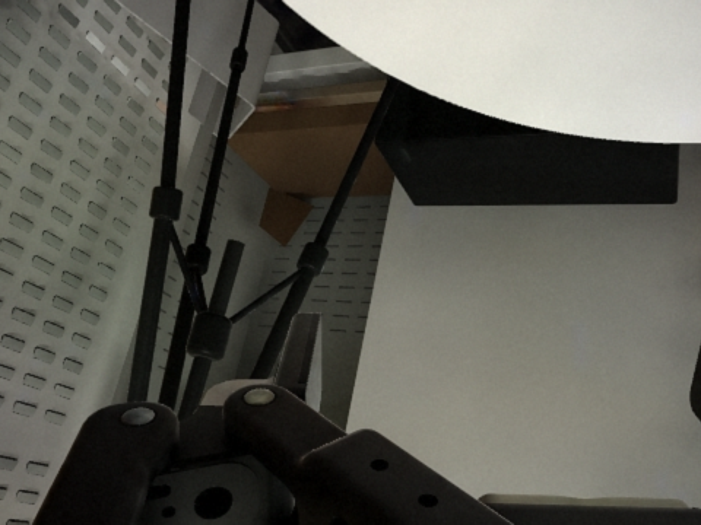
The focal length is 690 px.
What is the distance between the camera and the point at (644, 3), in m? 0.412
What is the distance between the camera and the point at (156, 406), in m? 0.111
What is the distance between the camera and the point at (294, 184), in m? 1.911
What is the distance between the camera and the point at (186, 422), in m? 0.116
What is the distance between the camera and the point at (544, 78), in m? 0.494
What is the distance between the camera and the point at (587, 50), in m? 0.458
